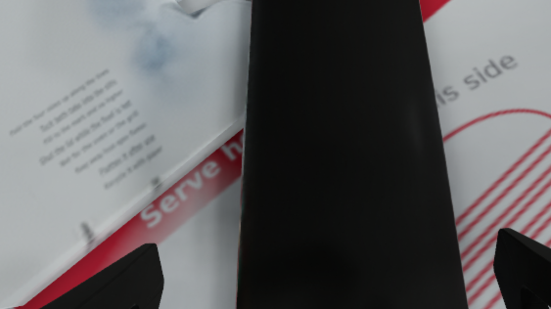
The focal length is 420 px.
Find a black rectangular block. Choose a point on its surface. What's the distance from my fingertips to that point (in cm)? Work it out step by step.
Where the fingertips would meet: at (329, 254), depth ≈ 11.3 cm
Black rectangular block: at (334, 23), depth ≈ 18.1 cm
Forward = object depth − fingertip depth = 18.1 − 11.3 = 6.8 cm
Right of the fingertips ≈ 0.2 cm
Down from the fingertips ≈ -7.3 cm
Distance = √(forward² + right² + down²) = √(6.8² + 0.2² + (-7.3)²) = 10.0 cm
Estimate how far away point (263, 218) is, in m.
0.150
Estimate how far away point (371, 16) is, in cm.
18.4
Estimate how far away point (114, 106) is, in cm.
18.3
